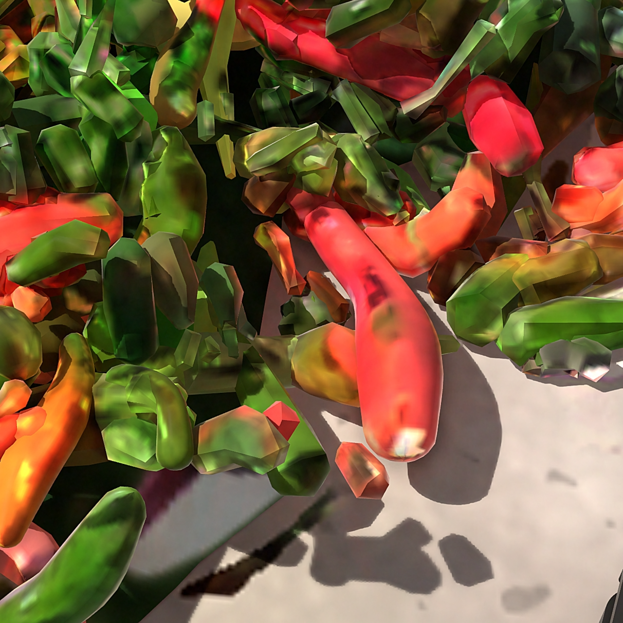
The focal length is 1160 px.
Of pixel <113, 400> and pixel <204, 265>, which has the smaller depth?
Pixel <113, 400>
how much further back is pixel <378, 14> compared to pixel <268, 448>
(Unit: m)
About 0.079 metres
Could you estimate how far the loose red pepper at <386, 316> is from the camera? (Unit: m)
About 0.343 metres
depth of pixel <537, 316>
(Unit: m)
About 0.364 metres
Looking at this photo, what's the depth of pixel <343, 376>? (Unit: m)
About 0.347 metres
What is the true 3D distance from pixel <378, 14> to pixel <204, 265>? (Unit: m)
About 0.097 metres
